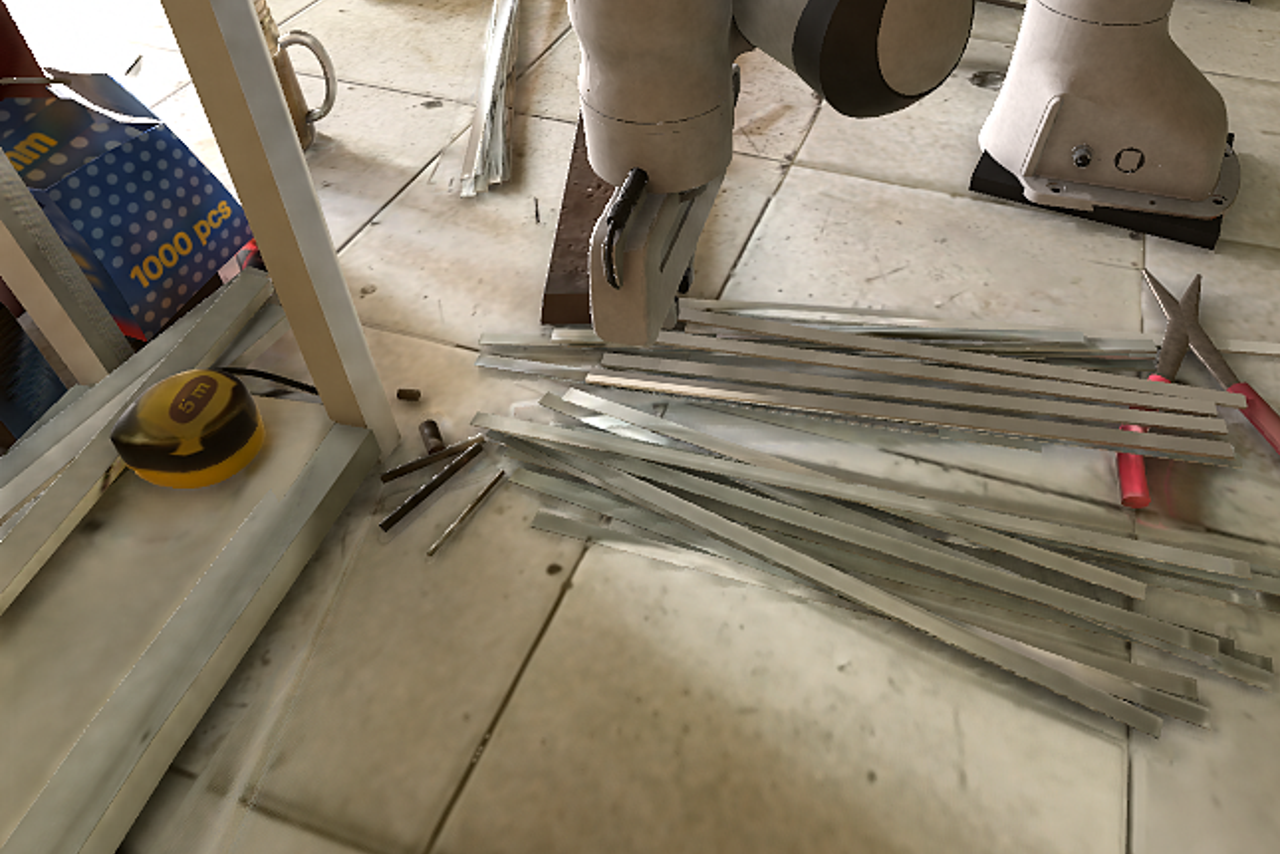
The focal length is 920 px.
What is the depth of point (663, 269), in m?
0.543
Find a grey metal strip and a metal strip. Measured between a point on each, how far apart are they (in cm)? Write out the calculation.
Grey metal strip: at (622, 511), depth ≈ 55.4 cm
Metal strip: at (772, 507), depth ≈ 54.9 cm
Gap across the image ≈ 9.1 cm
Depth gap = 55.4 − 54.9 = 0.5 cm
Total distance = √(gap across the image² + depth gap²) = √(9.1² + 0.5²) = 9.1 cm
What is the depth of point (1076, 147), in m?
0.758
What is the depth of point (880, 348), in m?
0.638
